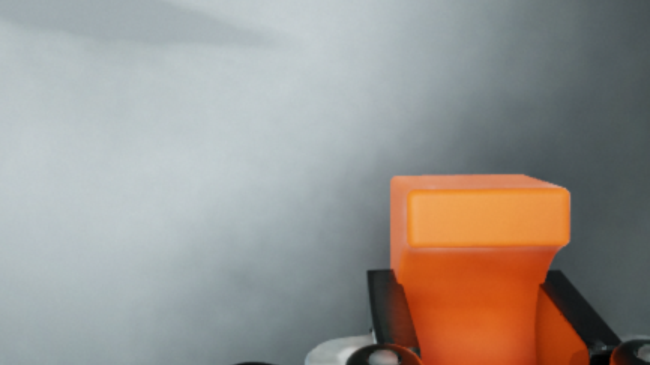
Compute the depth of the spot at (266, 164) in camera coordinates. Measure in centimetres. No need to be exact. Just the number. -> 23
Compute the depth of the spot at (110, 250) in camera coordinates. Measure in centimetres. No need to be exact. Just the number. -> 23
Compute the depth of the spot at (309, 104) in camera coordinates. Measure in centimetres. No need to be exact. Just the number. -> 23
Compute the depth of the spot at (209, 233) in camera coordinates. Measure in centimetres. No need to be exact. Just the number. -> 23
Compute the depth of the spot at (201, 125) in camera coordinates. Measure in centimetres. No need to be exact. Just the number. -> 22
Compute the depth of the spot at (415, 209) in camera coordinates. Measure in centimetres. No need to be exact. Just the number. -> 14
